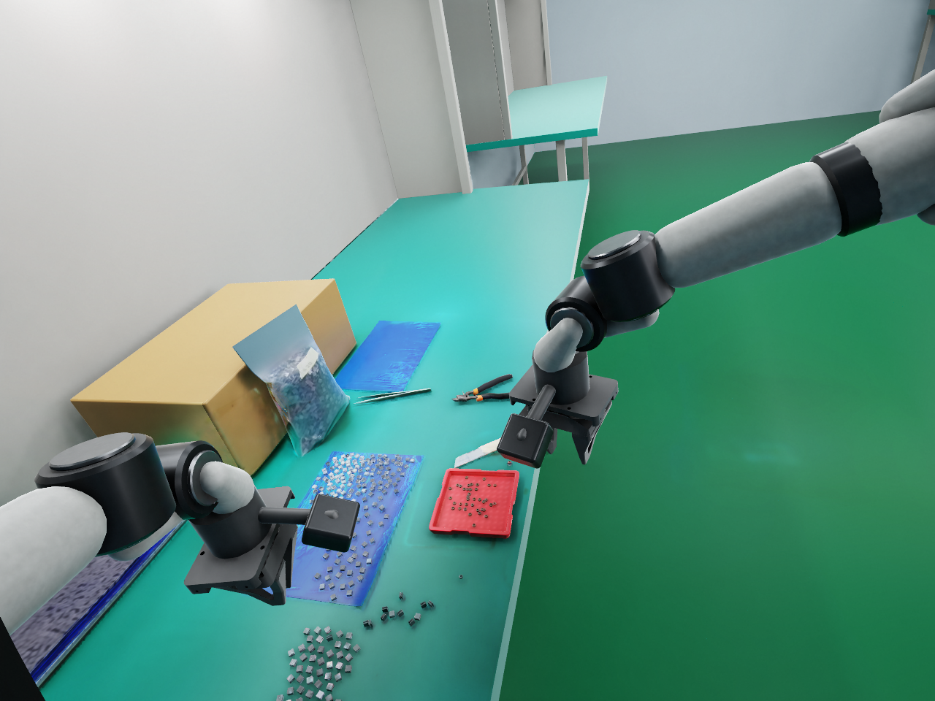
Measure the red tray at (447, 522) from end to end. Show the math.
Physical size ≈ 9.9 cm
Edge pixels: (436, 499), (513, 504)
Size in pixels = √((513 - 436)² + (504 - 499)²) = 77 px
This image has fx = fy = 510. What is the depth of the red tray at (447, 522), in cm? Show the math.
Distance from the camera = focal length · physical size / size in pixels = 510 · 9.9 / 77 = 65.6 cm
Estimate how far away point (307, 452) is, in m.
0.79
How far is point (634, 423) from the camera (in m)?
1.78
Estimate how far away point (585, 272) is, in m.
0.43
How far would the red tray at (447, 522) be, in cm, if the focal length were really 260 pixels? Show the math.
Distance from the camera = focal length · physical size / size in pixels = 260 · 9.9 / 77 = 33.4 cm
